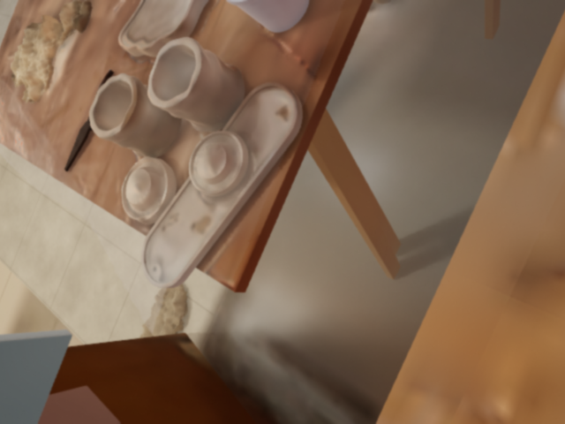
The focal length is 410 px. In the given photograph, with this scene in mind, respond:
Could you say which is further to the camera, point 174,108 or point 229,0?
point 174,108

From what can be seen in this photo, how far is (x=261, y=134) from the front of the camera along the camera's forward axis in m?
0.43

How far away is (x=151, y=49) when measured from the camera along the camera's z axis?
53.2 centimetres

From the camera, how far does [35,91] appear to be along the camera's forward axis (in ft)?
2.20

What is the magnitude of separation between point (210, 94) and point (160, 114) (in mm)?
85

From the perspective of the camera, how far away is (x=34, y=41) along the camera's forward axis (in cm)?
67.5

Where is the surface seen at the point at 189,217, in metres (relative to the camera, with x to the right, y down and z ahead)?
(-0.106, 0.006, 0.459)

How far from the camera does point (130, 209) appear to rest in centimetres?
50.5

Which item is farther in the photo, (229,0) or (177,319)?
(177,319)

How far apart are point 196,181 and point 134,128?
0.316 feet

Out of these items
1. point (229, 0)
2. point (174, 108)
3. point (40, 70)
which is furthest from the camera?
point (40, 70)

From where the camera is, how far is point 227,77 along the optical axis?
1.461 ft

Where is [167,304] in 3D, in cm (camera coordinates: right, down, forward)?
(-44.4, 35.6, 155.7)

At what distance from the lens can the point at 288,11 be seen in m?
0.41

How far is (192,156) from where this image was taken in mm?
455

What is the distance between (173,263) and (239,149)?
0.15 metres

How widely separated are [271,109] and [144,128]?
152mm
